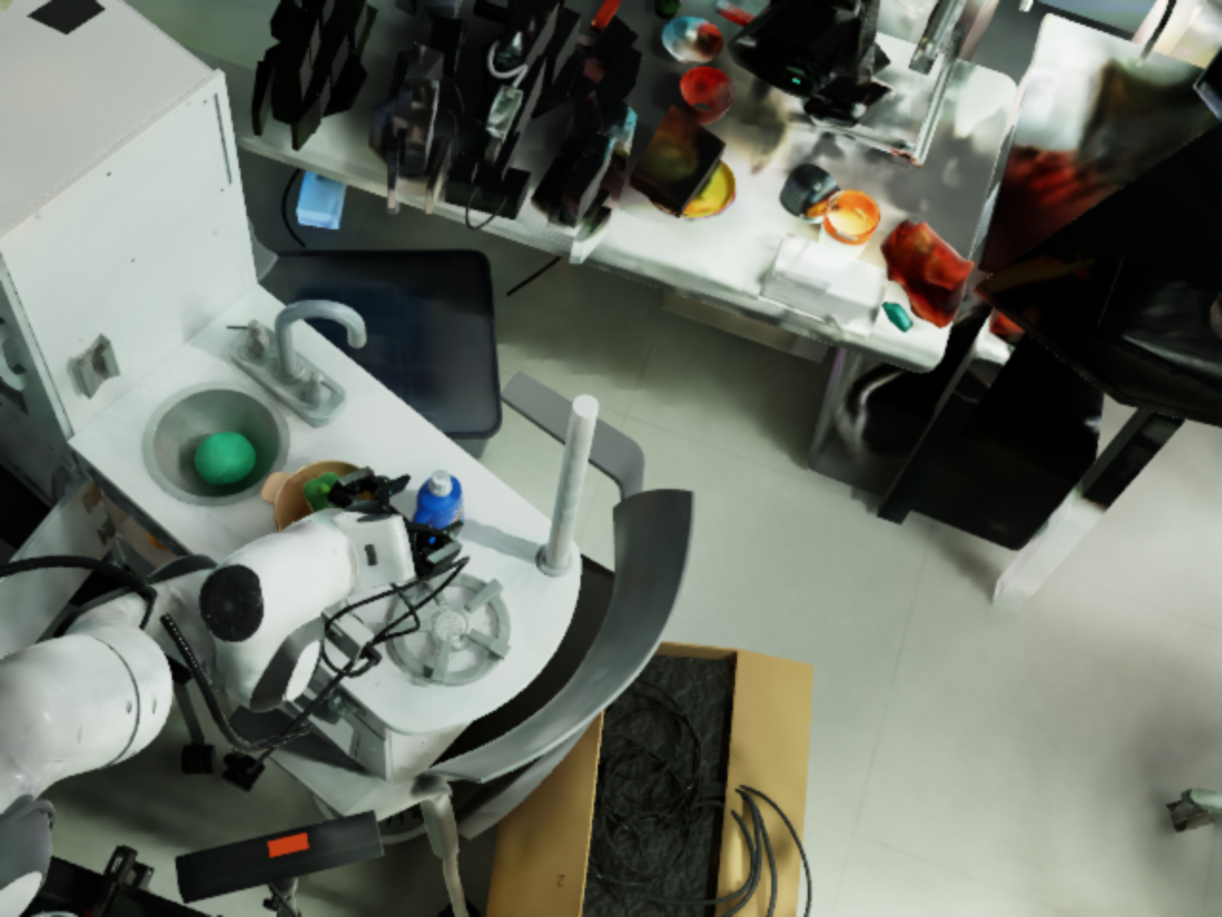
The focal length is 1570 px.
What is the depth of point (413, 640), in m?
1.73
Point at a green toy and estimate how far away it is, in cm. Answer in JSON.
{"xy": [220, 465], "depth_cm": 181.8}
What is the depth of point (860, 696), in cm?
273.8
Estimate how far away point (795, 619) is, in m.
2.79
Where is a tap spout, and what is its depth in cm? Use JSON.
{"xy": [296, 312], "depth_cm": 172.9}
